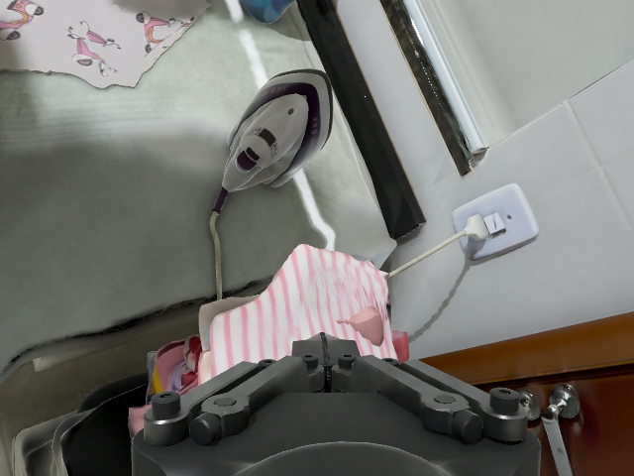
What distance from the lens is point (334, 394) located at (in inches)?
5.43

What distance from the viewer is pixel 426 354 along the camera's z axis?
0.85 m

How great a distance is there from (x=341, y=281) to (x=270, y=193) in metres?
0.40

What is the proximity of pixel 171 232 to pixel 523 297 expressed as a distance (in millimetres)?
480

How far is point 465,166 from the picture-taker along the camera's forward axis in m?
0.71

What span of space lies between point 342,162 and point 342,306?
0.51 m

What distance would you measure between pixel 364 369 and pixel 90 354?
1380mm

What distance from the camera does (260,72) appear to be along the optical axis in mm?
825

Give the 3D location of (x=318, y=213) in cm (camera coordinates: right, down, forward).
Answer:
(0.2, -3.8, 78.6)

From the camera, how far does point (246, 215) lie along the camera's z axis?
0.72m

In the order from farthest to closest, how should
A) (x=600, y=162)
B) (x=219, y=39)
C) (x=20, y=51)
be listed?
(x=219, y=39) > (x=20, y=51) > (x=600, y=162)

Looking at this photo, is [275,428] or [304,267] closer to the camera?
[275,428]

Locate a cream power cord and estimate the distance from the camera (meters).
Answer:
(477,228), 0.687 meters

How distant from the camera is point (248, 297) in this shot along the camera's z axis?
0.35m

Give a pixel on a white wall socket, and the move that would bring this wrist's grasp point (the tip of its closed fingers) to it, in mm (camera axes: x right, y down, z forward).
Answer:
(505, 200), offset (249, -95, 437)

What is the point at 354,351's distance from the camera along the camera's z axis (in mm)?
179

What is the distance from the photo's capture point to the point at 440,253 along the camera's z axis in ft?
2.57

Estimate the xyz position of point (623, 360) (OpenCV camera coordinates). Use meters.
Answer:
(0.358, 0.143, 0.585)

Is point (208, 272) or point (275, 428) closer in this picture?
point (275, 428)
